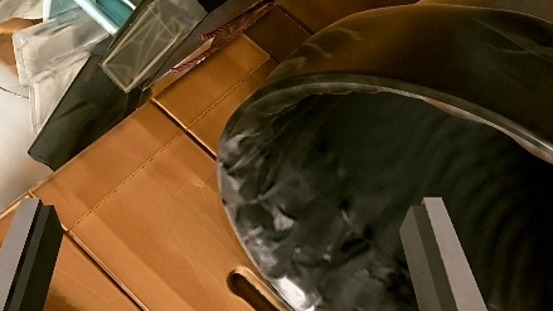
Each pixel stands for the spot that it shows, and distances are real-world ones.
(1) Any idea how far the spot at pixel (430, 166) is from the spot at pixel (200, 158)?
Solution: 22.8 cm
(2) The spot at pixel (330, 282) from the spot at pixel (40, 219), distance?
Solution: 35.9 cm
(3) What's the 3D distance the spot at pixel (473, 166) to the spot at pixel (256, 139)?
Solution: 26.9 cm
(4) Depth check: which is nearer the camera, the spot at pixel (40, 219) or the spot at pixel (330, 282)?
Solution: the spot at pixel (40, 219)
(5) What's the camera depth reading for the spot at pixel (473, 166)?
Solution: 51.7 cm
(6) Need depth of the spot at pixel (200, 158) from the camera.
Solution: 47.4 cm
